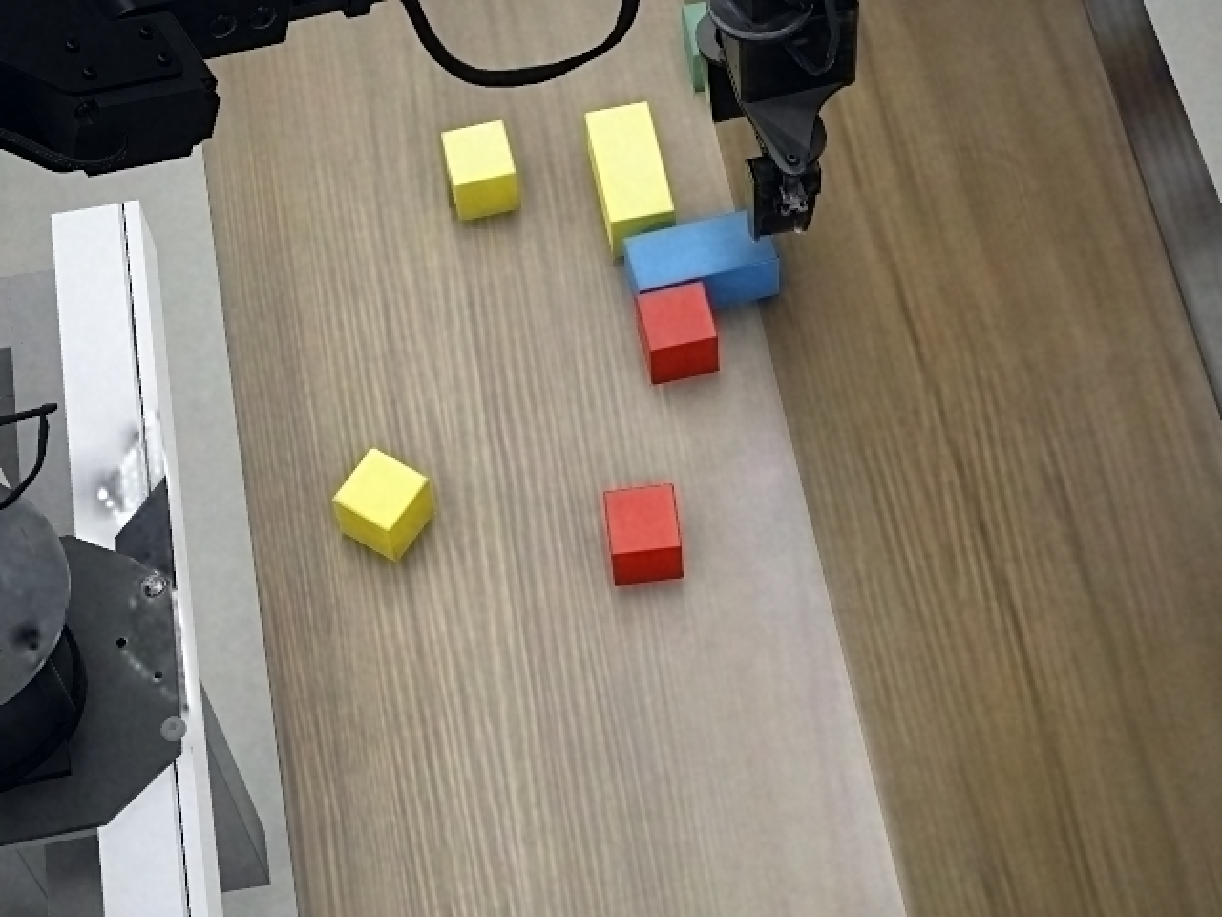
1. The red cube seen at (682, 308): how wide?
approximately 3.3 centimetres
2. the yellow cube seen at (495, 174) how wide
approximately 2.9 centimetres
